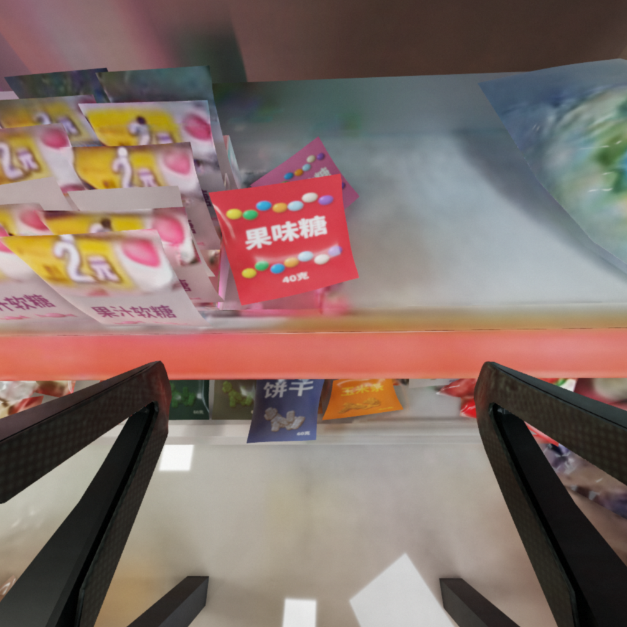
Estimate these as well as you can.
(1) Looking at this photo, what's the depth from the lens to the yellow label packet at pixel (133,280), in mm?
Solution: The camera is 175 millimeters from the yellow label packet at pixel (133,280).
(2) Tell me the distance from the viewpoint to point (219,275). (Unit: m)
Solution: Its depth is about 0.251 meters.
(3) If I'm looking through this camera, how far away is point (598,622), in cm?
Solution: Looks like 5.5 centimeters.
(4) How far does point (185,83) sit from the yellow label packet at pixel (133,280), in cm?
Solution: Around 16.2 centimeters.
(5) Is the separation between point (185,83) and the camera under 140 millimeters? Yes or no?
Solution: No
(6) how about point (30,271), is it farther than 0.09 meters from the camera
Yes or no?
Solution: Yes
